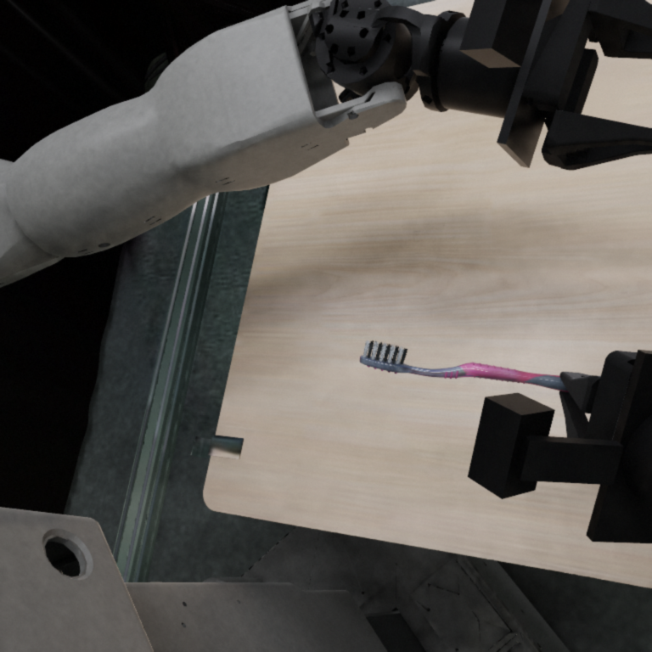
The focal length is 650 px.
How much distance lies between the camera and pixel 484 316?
1.913 ft

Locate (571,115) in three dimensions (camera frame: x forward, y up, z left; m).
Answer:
(0.363, 0.119, -0.138)

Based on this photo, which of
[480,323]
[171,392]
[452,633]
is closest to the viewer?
[480,323]

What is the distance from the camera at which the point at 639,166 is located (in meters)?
0.566

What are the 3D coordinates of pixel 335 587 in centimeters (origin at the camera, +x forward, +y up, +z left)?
(95.4, -38.6, -1.4)

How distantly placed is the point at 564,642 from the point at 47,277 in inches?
51.28

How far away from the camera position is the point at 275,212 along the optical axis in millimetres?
736

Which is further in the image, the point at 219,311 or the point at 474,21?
the point at 219,311

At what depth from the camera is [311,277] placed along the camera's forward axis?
2.240ft

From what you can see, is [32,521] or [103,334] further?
[103,334]

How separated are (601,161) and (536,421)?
0.196 m

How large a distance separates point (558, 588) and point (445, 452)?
641 mm

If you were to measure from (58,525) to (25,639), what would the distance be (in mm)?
78

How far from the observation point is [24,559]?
31.4 cm

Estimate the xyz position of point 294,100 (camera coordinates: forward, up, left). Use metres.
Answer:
(0.443, 0.155, 0.022)

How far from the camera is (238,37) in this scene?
45.6 centimetres

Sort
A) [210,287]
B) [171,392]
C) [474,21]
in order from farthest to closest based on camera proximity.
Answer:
[210,287], [171,392], [474,21]

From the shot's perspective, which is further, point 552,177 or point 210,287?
point 210,287

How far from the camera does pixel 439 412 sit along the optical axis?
22.49 inches

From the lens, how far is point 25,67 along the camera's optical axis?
146.8cm

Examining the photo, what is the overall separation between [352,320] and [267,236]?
0.158 metres

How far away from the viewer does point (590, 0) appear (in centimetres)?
35.9

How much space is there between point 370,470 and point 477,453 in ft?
0.924
